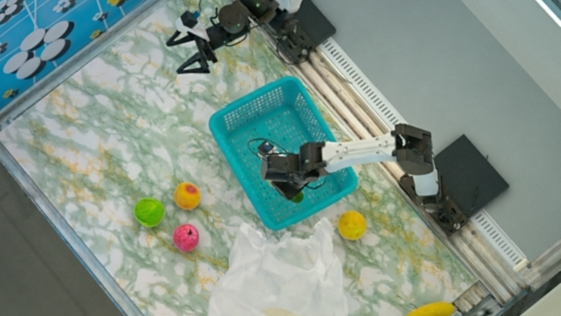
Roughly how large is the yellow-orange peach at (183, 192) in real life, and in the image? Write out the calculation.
Real size ~ 7.0 cm
Edges: (177, 186), (196, 205)
Size in the image = sqrt((196 - 177)**2 + (205 - 186)**2) = 27 px
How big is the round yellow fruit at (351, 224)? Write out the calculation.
Real size ~ 7.4 cm
Edges: (341, 215), (362, 235)
Size in the image = sqrt((362 - 341)**2 + (235 - 215)**2) = 29 px
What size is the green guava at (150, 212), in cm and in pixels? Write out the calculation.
Real size ~ 7.7 cm
Edges: (133, 212), (164, 212)
Size in the image = 164 - 133 = 31 px
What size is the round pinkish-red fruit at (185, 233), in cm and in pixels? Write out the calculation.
Real size ~ 7.0 cm
Edges: (185, 223), (185, 251)
Size in the image = 251 - 223 = 28 px
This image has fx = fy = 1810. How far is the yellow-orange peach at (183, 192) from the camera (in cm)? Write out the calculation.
Depth = focal length * real size / size in the image = 1810 * 7.0 / 27 = 469.3 cm
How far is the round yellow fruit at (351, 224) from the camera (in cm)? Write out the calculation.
Depth = focal length * real size / size in the image = 1810 * 7.4 / 29 = 461.9 cm
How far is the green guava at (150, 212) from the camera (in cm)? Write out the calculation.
Depth = focal length * real size / size in the image = 1810 * 7.7 / 31 = 449.6 cm
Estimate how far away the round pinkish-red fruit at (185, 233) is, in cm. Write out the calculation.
Depth = focal length * real size / size in the image = 1810 * 7.0 / 28 = 452.5 cm
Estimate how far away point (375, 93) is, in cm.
468.4
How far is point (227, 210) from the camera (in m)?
4.616
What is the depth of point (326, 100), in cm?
468.4
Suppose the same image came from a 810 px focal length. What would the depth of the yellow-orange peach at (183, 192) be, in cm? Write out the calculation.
Depth = focal length * real size / size in the image = 810 * 7.0 / 27 = 210.0 cm
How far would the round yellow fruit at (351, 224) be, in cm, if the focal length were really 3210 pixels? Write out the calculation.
Depth = focal length * real size / size in the image = 3210 * 7.4 / 29 = 819.1 cm
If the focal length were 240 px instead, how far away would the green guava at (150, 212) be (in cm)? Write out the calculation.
Depth = focal length * real size / size in the image = 240 * 7.7 / 31 = 59.6 cm
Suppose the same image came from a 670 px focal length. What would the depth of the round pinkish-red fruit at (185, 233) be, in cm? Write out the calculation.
Depth = focal length * real size / size in the image = 670 * 7.0 / 28 = 167.5 cm
